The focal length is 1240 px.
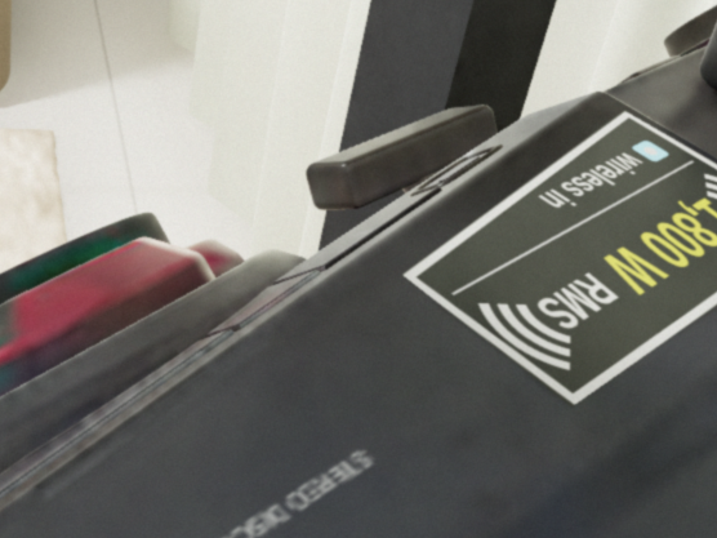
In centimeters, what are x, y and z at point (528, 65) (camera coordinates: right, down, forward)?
(7.6, -9.1, 55.2)

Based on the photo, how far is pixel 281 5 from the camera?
1771 mm

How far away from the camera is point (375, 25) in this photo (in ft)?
1.79

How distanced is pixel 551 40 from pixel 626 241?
31.30 inches

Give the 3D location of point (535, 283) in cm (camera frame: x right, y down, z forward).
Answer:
(2.6, 0.2, 18.0)

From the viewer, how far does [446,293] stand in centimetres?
17.4

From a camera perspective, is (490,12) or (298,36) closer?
(490,12)

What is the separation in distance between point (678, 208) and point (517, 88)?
0.36 m

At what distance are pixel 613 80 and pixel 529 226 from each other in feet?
2.11

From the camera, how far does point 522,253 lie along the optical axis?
18.5 cm

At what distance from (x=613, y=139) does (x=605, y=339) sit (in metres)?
0.06

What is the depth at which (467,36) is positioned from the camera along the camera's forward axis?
1.670ft

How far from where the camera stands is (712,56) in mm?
238

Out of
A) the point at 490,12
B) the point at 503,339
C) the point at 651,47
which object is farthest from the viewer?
the point at 651,47

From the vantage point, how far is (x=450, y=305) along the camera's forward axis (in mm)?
172

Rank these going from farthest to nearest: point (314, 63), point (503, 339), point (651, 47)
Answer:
point (314, 63) > point (651, 47) > point (503, 339)

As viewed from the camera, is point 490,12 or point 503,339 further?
point 490,12

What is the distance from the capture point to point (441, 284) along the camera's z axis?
0.576 ft

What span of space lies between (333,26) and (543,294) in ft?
4.45

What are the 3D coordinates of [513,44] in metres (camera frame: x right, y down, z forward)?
(0.067, -0.097, 0.535)

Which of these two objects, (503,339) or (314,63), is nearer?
(503,339)

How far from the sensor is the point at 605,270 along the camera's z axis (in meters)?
0.19

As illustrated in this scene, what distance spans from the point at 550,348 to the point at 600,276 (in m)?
0.02
